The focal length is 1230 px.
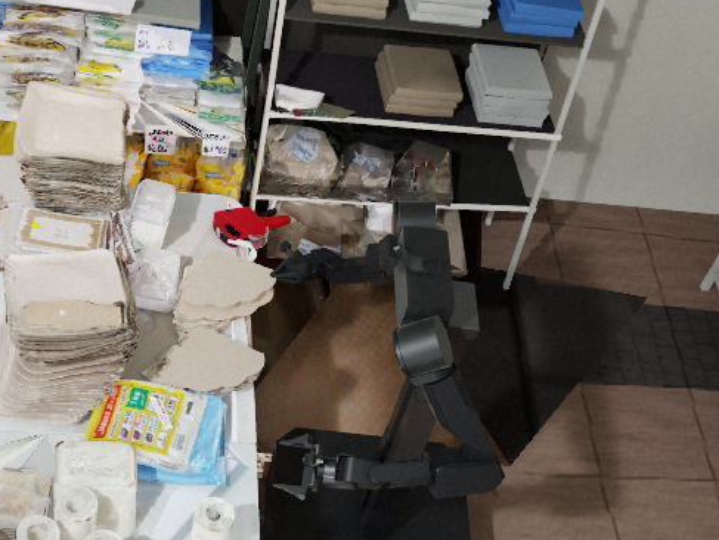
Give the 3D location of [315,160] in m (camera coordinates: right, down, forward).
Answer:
(-0.156, -0.387, 4.344)

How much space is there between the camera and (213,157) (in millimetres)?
4220

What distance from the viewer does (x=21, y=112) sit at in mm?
3348

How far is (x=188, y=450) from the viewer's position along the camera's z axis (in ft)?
10.071

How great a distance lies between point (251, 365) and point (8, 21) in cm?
146.5

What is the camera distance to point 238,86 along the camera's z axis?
4.257 meters

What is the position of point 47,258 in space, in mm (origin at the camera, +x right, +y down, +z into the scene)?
(-802, -29, 3178)

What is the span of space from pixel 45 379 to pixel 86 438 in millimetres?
193

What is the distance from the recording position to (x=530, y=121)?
4399mm

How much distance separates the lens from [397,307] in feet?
9.689

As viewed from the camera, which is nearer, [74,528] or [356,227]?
[74,528]

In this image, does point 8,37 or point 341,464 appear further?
point 8,37

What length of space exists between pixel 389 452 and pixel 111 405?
2.756 feet

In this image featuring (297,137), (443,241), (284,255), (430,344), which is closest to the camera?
(430,344)

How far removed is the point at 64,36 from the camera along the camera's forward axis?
13.160 ft

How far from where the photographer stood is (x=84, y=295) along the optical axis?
3092mm

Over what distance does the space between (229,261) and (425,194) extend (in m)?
1.142

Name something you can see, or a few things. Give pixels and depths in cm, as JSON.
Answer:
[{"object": "plastic-wrapped beige pack", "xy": [306, 165], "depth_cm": 431.2}, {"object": "large cardboard tray", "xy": [62, 281], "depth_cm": 312.1}, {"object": "doily pack", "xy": [56, 230], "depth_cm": 335.2}, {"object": "red pricing gun", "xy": [234, 227], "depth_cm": 369.9}]
